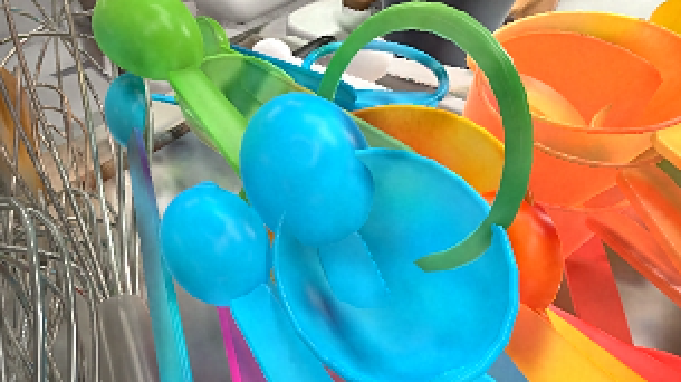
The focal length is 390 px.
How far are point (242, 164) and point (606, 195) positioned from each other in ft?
0.49

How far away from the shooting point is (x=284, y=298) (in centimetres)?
6.7

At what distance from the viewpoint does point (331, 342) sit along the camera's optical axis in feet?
0.22

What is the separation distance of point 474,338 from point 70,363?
75 millimetres

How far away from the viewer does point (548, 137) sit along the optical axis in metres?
0.15

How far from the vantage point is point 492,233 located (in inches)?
2.65

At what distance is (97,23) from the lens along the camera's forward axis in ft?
0.33

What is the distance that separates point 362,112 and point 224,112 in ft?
0.13

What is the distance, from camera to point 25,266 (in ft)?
0.30

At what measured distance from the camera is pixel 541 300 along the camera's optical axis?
0.09 m

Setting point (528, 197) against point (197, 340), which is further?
point (197, 340)

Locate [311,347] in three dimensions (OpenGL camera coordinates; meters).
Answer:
(-0.005, -0.026, -0.062)

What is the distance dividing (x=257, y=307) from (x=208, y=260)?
1.3cm

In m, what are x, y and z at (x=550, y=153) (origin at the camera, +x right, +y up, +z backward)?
(0.063, 0.010, -0.142)

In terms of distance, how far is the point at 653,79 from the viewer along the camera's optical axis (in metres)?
0.17

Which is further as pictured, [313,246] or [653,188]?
[653,188]

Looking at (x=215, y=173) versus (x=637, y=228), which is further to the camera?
(x=215, y=173)

